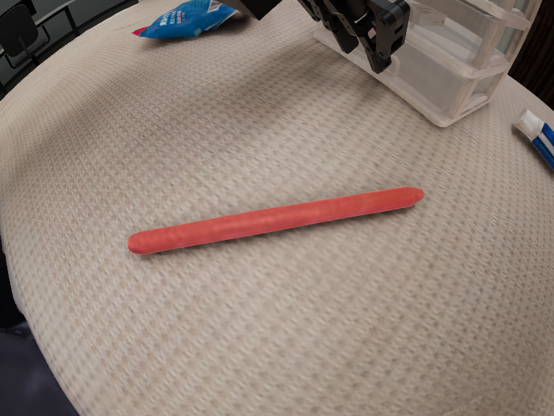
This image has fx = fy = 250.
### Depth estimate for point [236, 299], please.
13.7 cm.

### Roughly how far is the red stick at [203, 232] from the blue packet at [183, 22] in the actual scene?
34.5 cm.

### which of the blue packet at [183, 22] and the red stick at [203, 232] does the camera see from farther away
The blue packet.

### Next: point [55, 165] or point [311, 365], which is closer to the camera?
Point [311, 365].

